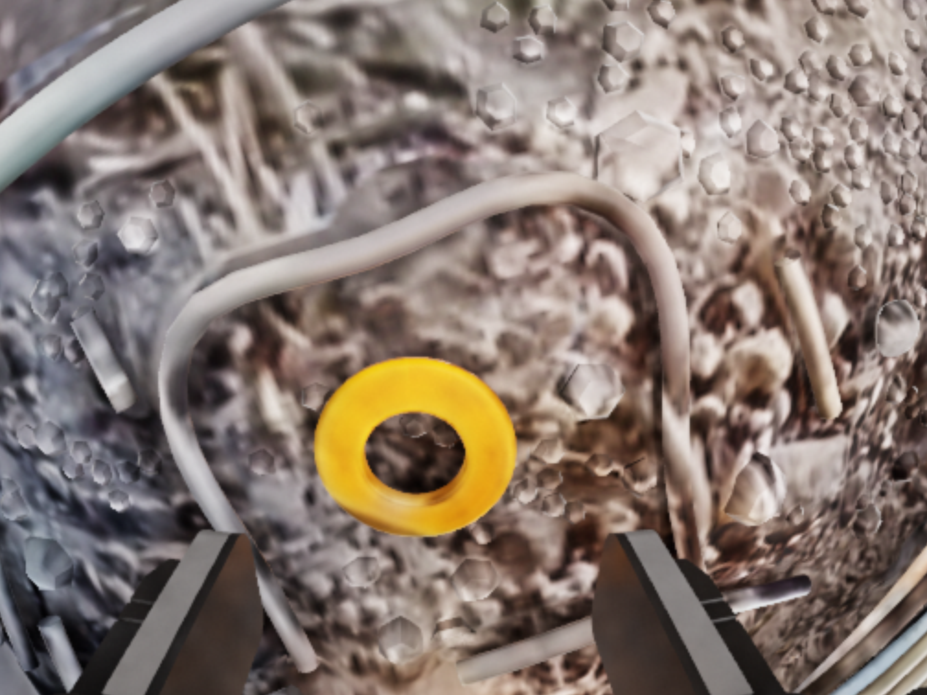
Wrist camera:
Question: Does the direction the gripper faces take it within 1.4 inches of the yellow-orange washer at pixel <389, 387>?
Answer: Yes.

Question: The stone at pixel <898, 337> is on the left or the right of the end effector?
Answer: Right.

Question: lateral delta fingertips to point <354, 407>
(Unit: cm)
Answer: 1.4 centimetres left.

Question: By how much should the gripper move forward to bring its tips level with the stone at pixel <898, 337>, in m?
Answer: 0.034 metres.

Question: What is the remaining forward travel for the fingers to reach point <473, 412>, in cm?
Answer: 3.2 centimetres.

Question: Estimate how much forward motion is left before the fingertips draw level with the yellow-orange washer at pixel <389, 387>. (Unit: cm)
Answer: 3.2 centimetres.

